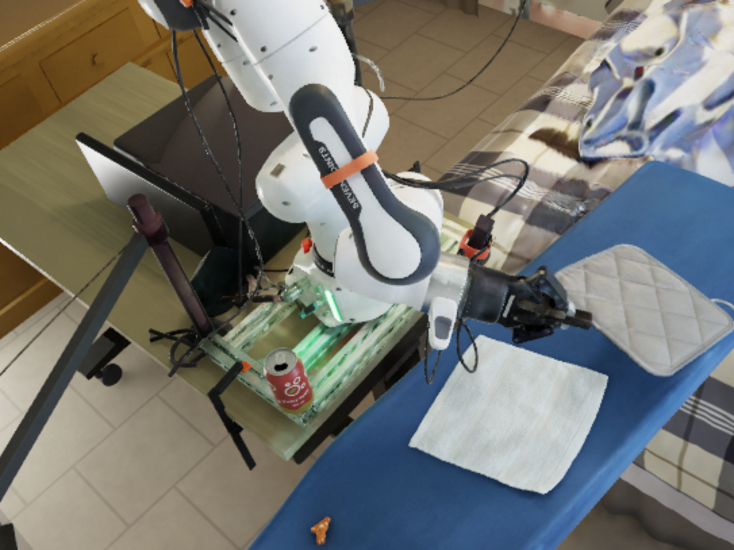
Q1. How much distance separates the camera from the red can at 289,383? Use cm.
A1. approximately 124.7 cm

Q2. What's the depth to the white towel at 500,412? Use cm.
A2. approximately 119.2 cm

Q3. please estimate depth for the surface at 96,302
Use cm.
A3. approximately 117.2 cm

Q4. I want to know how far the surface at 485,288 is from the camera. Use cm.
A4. approximately 104.0 cm

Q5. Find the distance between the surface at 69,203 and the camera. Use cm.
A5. approximately 185.0 cm

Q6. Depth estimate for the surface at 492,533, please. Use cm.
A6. approximately 106.7 cm

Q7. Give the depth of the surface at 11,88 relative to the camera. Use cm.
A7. approximately 236.6 cm

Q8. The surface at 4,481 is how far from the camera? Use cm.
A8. approximately 100.0 cm

